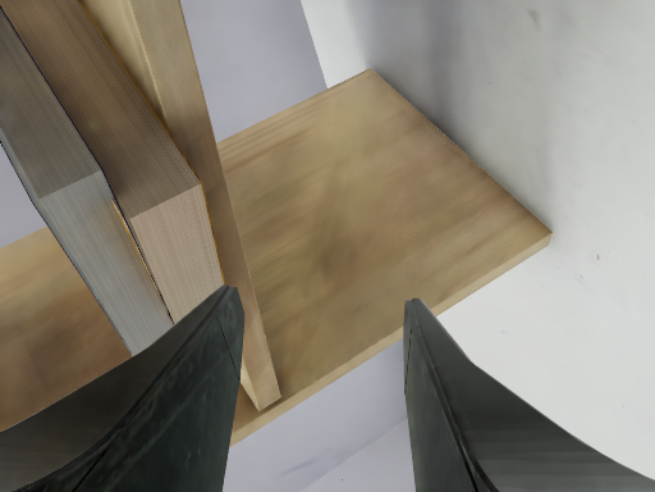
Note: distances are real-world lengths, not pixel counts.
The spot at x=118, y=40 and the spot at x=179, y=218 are 5.8 centimeters apart.
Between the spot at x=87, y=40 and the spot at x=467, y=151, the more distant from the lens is the spot at x=467, y=151.
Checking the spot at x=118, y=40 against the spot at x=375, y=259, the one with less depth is the spot at x=118, y=40.
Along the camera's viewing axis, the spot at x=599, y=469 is 6.8 centimeters out.
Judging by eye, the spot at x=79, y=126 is 22.0 centimeters from the camera.
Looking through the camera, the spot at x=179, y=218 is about 21.9 centimeters away.
